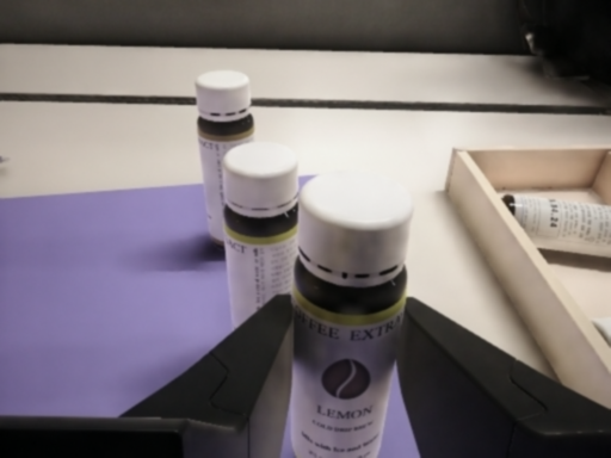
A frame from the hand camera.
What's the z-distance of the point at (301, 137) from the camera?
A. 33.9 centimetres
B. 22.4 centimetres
A
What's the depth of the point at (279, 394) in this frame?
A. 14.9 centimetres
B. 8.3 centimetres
B
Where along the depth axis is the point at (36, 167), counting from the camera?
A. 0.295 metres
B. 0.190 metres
A
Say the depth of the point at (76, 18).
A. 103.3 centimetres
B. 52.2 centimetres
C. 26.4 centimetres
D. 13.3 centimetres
B
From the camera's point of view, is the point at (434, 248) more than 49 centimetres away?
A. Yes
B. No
B
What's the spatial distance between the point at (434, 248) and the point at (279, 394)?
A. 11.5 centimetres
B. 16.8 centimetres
B
